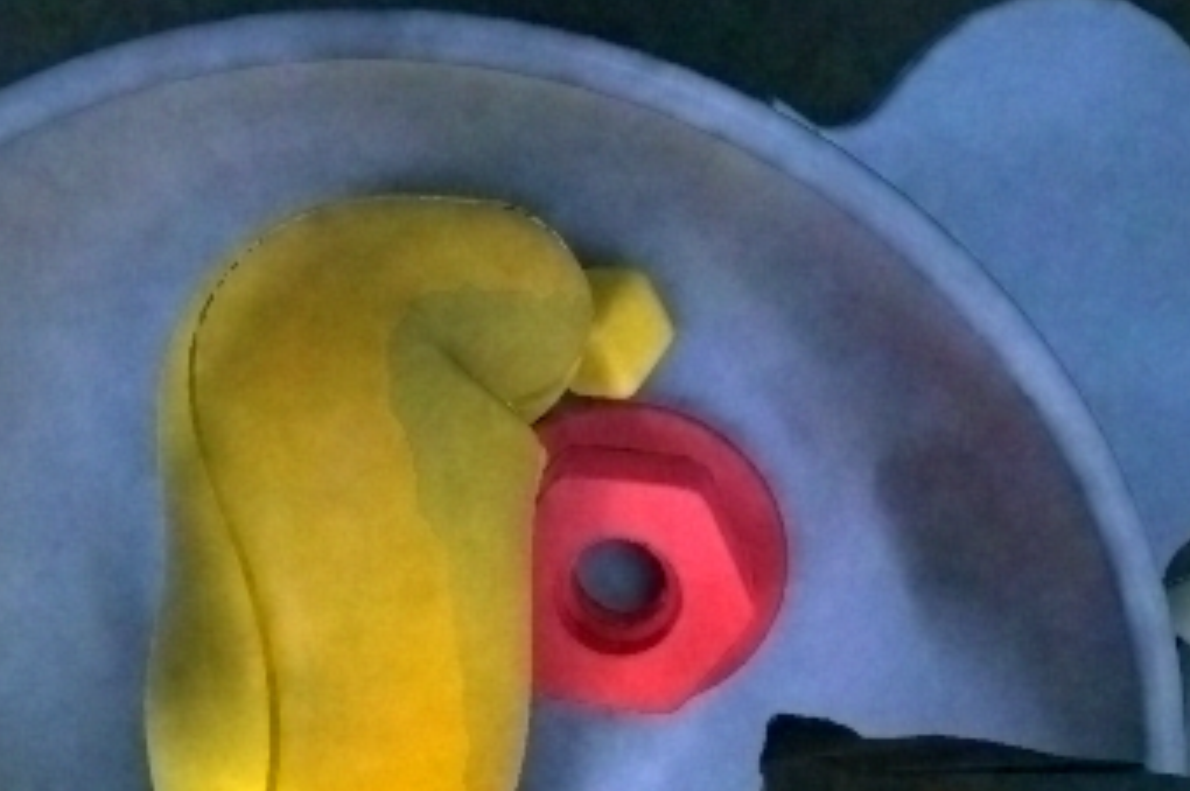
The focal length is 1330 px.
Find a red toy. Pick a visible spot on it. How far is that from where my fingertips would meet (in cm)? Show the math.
Where the fingertips would meet: pixel (366, 772), depth: about 10.3 cm
Red toy: pixel (659, 474), depth: about 13.3 cm
Ahead = object depth - fingertip depth = 13.3 - 10.3 = 3.0 cm
Right of the fingertips: about 2.7 cm
Down from the fingertips: about -2.2 cm
Total distance = sqrt(ahead^2 + right^2 + down^2) = sqrt(3.0^2 + 2.7^2 + (-2.2)^2) = 4.6 cm
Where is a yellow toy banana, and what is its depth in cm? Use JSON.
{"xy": [351, 428], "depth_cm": 10.6}
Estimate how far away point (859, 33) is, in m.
0.138
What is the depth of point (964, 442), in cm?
11.2
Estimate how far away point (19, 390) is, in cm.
13.4
